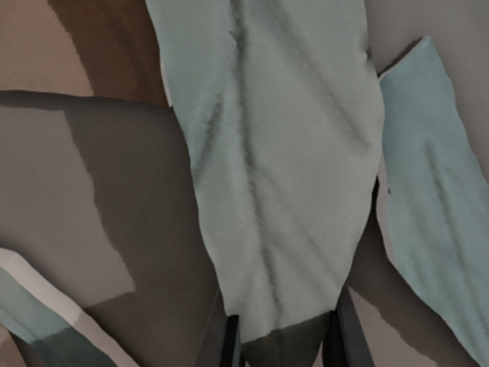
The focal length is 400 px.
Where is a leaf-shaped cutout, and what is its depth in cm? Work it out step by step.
Position in the image: (312, 139)
Opposite edges: (190, 166), (384, 109)
Span in the image = √((384 - 190)² + (166 - 109)²) = 202 px
Real span ≈ 4.4 cm
Depth = focal length × real span / span in the image = 400 × 4.4 / 202 = 8.7 cm
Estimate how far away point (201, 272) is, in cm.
14.0
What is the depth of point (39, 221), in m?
0.13
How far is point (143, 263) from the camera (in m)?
0.14
